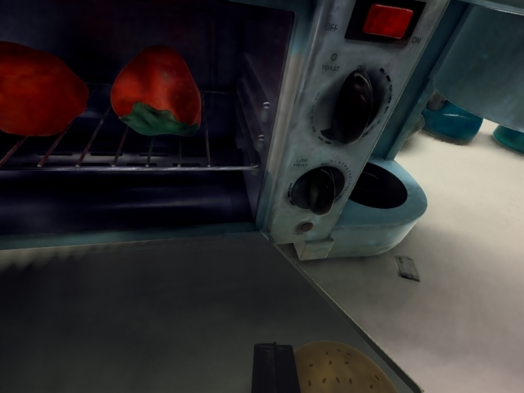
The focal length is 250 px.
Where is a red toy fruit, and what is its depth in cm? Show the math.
Position in the image: (156, 99)
Opposite edges: (155, 45), (155, 134)
Size in pixels = 134 - 45 = 89 px
Real size: about 5.3 cm
Depth = focal length * real size / size in pixels = 250 * 5.3 / 89 = 14.9 cm
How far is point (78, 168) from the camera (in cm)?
14.0
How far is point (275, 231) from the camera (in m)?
0.190
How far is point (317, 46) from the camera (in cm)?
10.6
